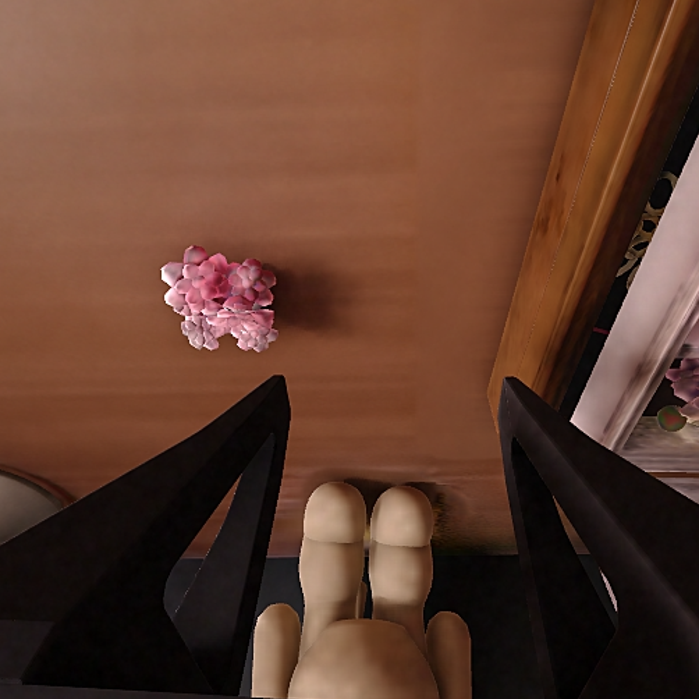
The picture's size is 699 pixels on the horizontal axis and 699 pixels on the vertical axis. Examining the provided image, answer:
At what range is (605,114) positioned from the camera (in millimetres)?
123

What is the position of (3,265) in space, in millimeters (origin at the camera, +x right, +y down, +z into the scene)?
(-146, -36, 202)

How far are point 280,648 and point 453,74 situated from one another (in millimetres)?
279

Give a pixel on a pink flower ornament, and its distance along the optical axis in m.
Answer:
[208,291], 0.176 m

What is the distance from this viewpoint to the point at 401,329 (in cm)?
21.6

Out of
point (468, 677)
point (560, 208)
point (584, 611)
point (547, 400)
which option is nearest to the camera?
point (584, 611)

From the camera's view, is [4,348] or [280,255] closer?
[280,255]

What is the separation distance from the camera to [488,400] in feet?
0.81

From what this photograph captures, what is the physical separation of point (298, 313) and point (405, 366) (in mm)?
60

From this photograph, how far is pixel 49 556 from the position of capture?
5.7 centimetres

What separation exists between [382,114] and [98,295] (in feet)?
0.48

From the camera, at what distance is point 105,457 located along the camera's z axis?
29.2 cm

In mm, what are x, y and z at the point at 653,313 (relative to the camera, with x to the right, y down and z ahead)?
(88, -10, 129)

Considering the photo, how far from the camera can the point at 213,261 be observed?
17.4cm

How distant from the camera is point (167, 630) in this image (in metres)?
0.07

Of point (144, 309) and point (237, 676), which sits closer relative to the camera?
point (237, 676)

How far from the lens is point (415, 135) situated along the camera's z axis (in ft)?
0.52

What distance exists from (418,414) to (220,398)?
0.11 metres
